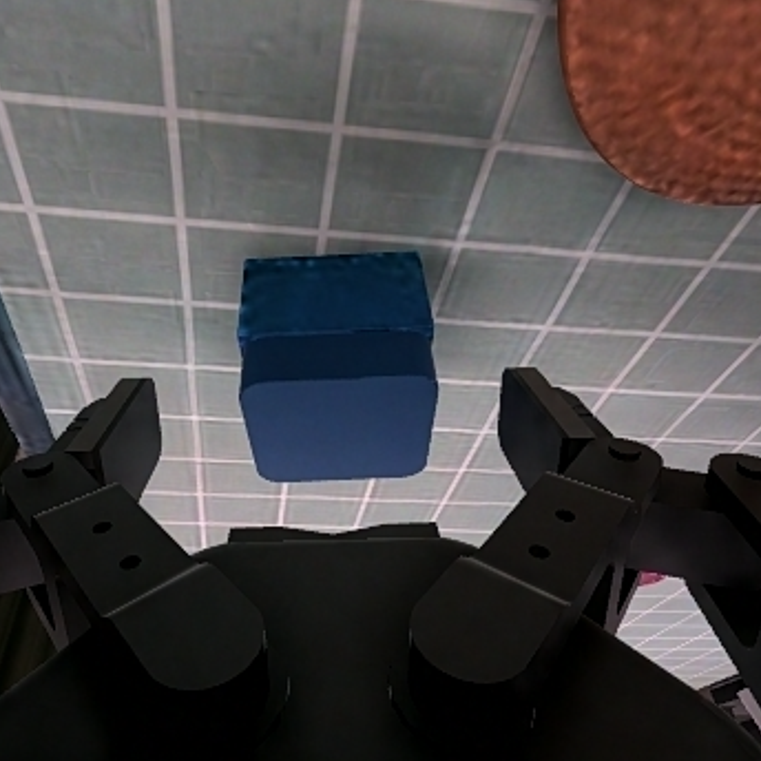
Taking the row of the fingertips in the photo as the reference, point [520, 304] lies above it.
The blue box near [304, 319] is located 4cm from the end effector's fingertips.
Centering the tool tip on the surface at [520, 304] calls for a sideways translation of 8cm to the right.
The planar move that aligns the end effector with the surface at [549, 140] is 7cm to the right and 6cm up.
